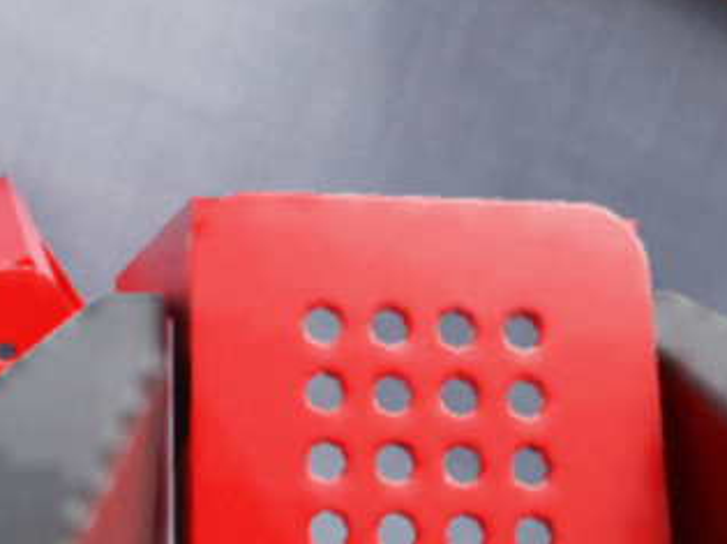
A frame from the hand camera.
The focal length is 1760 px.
**Question:** is point 225,157 nearer to camera compared to point 197,303
**Answer:** no

**Question:** is the red toy stool at 591,305 nearer to camera compared to point 527,72
**Answer:** yes

**Question:** is point 718,160 nearer to camera compared to point 19,448
**Answer:** no

